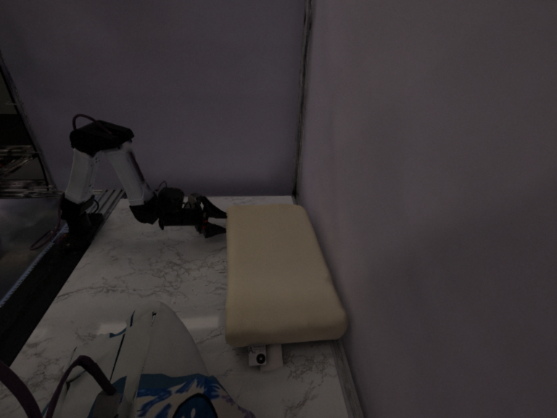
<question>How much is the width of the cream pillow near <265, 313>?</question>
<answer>0.272 m</answer>
